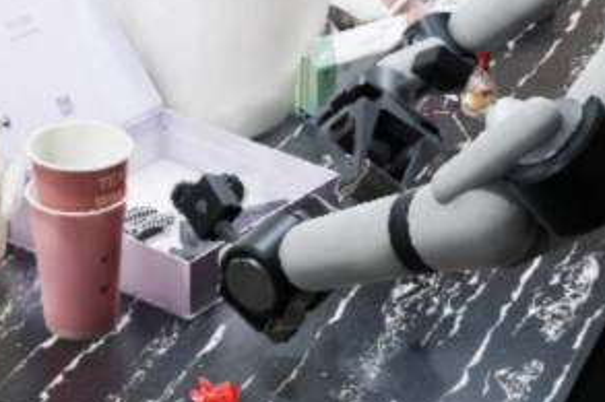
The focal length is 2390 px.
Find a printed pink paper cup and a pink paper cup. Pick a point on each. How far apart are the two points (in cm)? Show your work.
Printed pink paper cup: at (81, 170), depth ≈ 202.1 cm
Pink paper cup: at (83, 279), depth ≈ 208.7 cm
Difference in the image plane ≈ 9.3 cm
Depth difference = 208.7 - 202.1 = 6.6 cm
Total distance = √(difference in the image plane² + depth difference²) = √(9.3² + 6.6²) = 11.4 cm
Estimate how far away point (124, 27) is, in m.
2.39
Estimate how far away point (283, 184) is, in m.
2.34
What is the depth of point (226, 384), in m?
2.03
